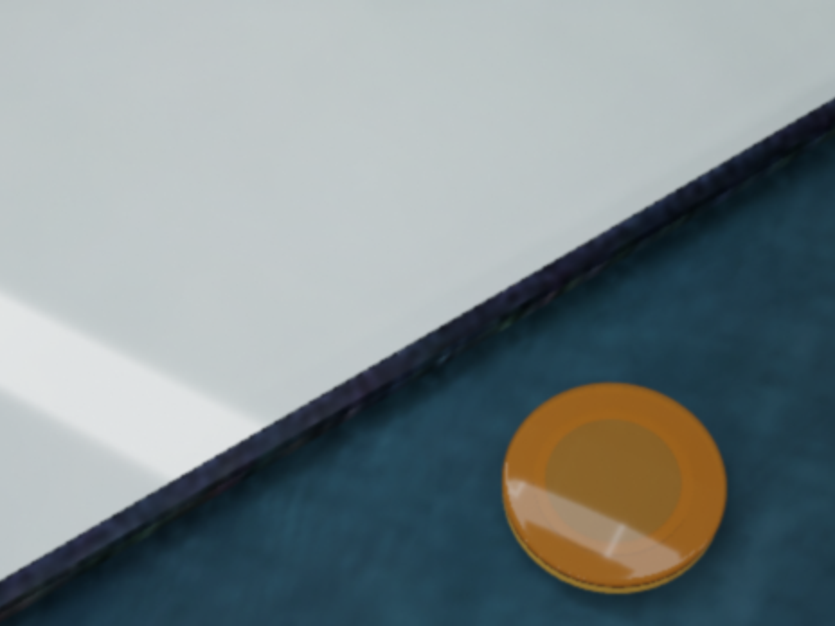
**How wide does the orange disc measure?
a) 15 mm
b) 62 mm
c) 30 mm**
c

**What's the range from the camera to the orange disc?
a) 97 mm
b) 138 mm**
b

